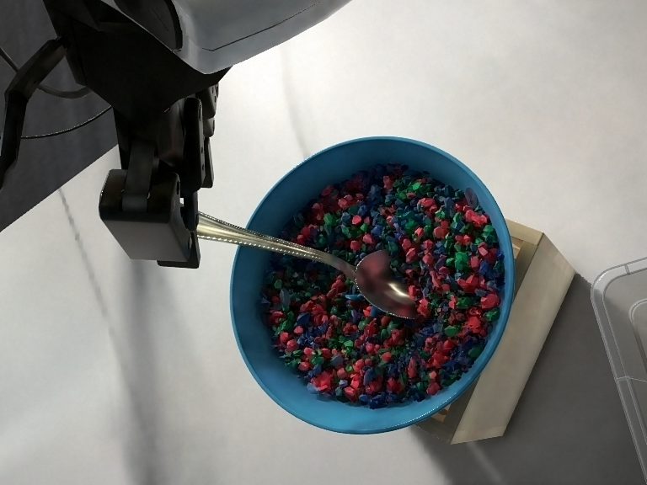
The blue bowl near x=272, y=207 appears at a camera distance of 45.5cm.
The camera is separated from the metal spoon near x=367, y=274 by 43.3cm.
Pixel x=447, y=39 and pixel x=354, y=275 differ in depth, and the closer of them is pixel x=354, y=275.
Along the camera's viewing axis, pixel x=388, y=391 is 40.9cm out.
